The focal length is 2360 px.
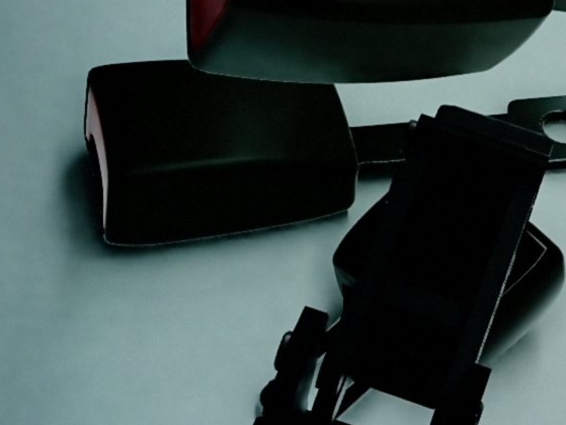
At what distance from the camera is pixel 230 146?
66.6 centimetres

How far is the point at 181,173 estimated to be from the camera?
659 mm

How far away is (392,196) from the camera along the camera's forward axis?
1.032 ft

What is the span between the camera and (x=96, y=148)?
68.5cm

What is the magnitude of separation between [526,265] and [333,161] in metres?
0.072

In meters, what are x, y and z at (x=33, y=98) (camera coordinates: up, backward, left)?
(0.035, -0.725, 0.076)

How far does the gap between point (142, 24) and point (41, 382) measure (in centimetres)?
15.0

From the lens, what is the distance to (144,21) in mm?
751

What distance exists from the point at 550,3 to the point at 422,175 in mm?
200

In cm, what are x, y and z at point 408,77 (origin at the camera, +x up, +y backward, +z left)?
(3.1, -54.0, -2.9)

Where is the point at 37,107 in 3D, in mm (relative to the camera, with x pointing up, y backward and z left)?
(32, -722, 75)

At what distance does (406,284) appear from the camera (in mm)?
306

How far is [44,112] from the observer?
72.1 centimetres

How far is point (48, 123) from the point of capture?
28.24 inches

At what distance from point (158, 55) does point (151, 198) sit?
89 mm

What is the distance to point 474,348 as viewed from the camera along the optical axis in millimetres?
299
